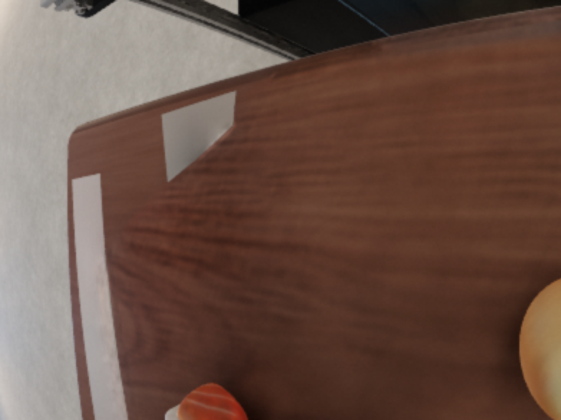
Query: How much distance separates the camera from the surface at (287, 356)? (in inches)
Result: That's 6.4 inches.
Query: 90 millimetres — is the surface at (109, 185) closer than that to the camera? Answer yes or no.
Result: No
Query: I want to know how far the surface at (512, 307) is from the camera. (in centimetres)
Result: About 11.5 centimetres.
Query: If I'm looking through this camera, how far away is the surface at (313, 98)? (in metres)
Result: Depth: 0.154 metres.
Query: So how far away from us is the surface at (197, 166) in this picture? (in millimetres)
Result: Somewhere near 190 millimetres.
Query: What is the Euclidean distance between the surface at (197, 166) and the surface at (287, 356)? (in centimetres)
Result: Roughly 8.8 centimetres in a straight line.
